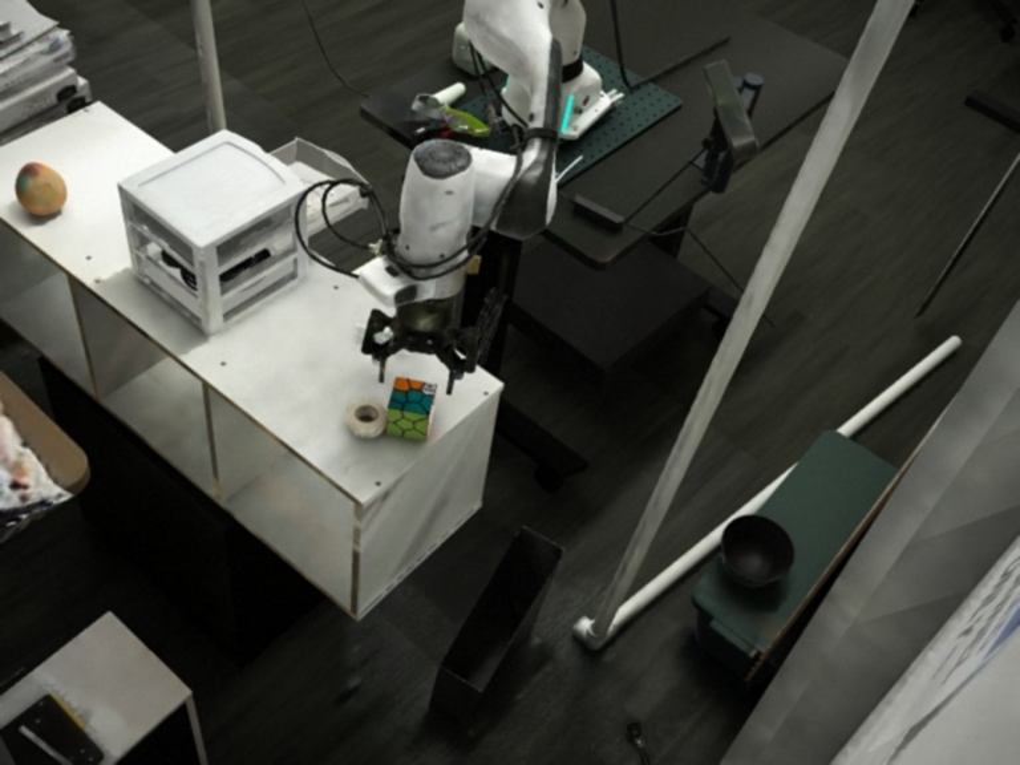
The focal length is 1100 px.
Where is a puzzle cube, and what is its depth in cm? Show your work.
Position in the image: (411, 417)
Edges: (405, 436), (416, 380)
Size in pixels = √((416 - 405)² + (436 - 380)²) = 57 px
True size ≈ 7.9 cm
Depth = focal length · true size / size in pixels = 1100 · 7.9 / 57 = 152.5 cm
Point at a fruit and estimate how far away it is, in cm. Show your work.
Position in the image: (31, 181)
Edges: (33, 213), (49, 166)
Size in pixels = √((49 - 33)² + (213 - 166)²) = 50 px
True size ≈ 7.7 cm
Depth = focal length · true size / size in pixels = 1100 · 7.7 / 50 = 169.4 cm
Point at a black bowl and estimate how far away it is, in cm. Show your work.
Position in the image: (764, 547)
Edges: (721, 550), (793, 550)
Size in pixels = 793 - 721 = 72 px
True size ≈ 14.0 cm
Depth = focal length · true size / size in pixels = 1100 · 14.0 / 72 = 213.9 cm
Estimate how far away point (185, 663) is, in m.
2.113
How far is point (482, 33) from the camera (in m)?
1.391
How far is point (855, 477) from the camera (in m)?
2.408
